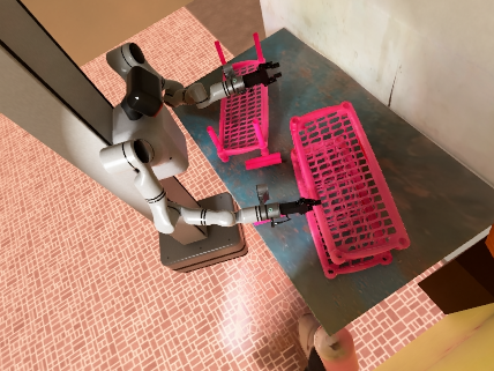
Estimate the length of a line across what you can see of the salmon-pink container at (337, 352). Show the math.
Real size ≈ 15.1 cm
Edges: (319, 357), (355, 349)
Size in the image = √((355 − 319)² + (357 − 349)²) = 37 px
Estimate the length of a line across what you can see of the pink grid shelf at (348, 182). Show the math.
Real size ≈ 26.0 cm
Edges: (309, 196), (382, 171)
Size in the image = √((382 − 309)² + (196 − 171)²) = 77 px
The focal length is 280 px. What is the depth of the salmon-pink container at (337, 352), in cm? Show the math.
Depth = focal length × real size / size in the image = 280 × 15.1 / 37 = 114.3 cm
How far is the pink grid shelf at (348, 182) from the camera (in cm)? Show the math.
Depth = focal length × real size / size in the image = 280 × 26.0 / 77 = 94.5 cm
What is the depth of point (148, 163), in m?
0.844
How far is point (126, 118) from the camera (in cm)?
96.8
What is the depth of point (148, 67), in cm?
106.8
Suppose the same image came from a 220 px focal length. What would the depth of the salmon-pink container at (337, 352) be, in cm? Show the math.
Depth = focal length × real size / size in the image = 220 × 15.1 / 37 = 89.8 cm
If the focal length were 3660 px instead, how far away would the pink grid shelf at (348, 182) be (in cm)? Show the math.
Depth = focal length × real size / size in the image = 3660 × 26.0 / 77 = 1235.8 cm
